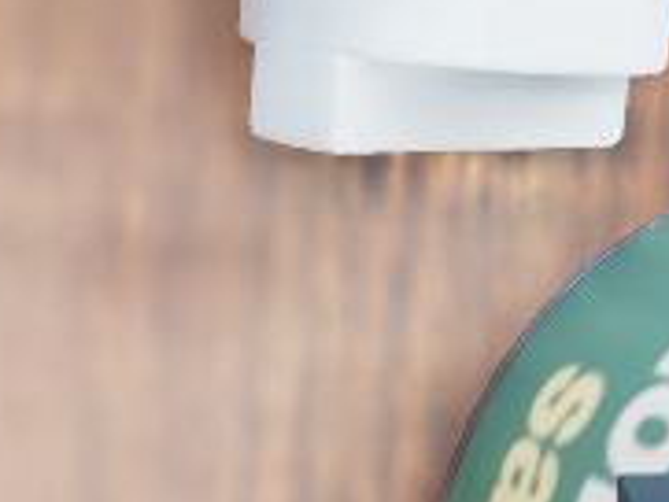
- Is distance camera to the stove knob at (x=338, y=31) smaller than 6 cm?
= no
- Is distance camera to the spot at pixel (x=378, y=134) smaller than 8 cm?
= no
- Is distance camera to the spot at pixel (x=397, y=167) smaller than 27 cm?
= yes
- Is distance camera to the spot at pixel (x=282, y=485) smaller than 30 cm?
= yes
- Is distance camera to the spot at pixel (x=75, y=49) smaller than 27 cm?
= yes
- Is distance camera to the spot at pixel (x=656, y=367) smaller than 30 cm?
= yes
